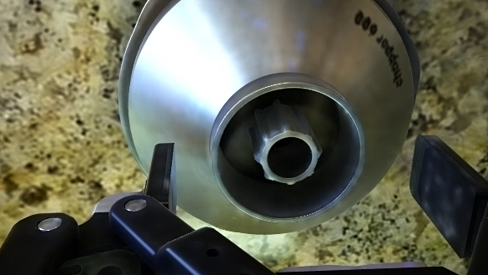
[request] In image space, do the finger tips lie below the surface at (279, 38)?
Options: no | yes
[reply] yes
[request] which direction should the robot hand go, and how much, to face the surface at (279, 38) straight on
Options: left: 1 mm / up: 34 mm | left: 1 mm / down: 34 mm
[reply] left: 1 mm / up: 34 mm
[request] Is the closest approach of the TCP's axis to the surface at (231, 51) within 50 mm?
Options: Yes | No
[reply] Yes
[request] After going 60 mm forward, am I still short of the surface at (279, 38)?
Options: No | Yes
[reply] No
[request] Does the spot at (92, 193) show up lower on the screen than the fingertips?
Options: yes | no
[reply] yes
